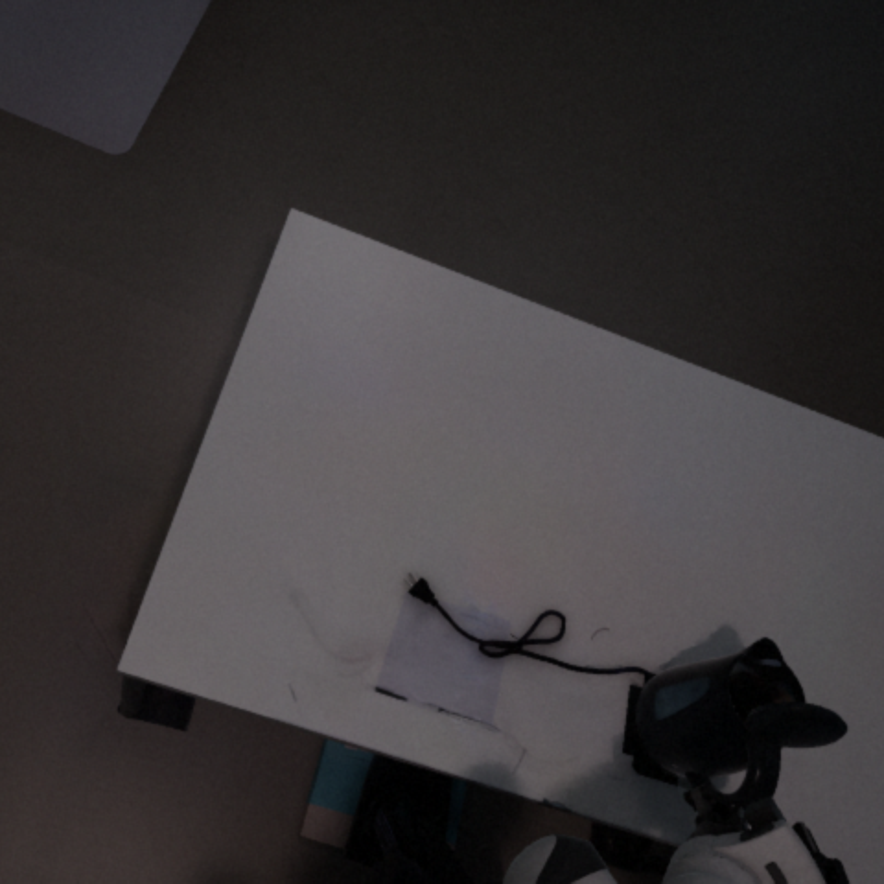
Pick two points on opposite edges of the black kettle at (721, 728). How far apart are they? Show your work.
Physical size ≈ 21.9 cm
Edge pixels: (672, 771), (791, 668)
Size in pixels = √((791 - 672)² + (771 - 668)²) = 157 px
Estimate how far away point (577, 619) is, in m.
1.37
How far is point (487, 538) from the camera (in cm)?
137.9
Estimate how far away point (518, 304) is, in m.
1.56
